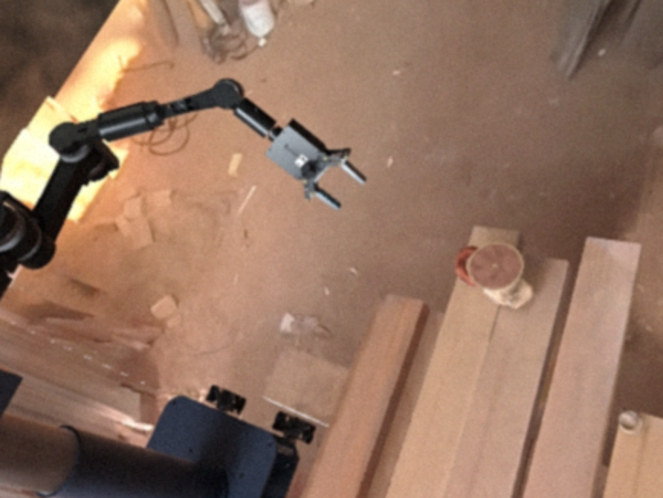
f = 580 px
What is the depth value of the wooden plank at (352, 445) in meters? A rough figure will do. Tell me briefly. Depth: 1.1m.
Hey, which is nearer the camera, point (390, 413) or point (312, 430)? Tell me briefly. Point (390, 413), I think.
I'd like to know which is nearer the camera: point (197, 451) or point (281, 368). Tell me briefly. Should be point (281, 368).
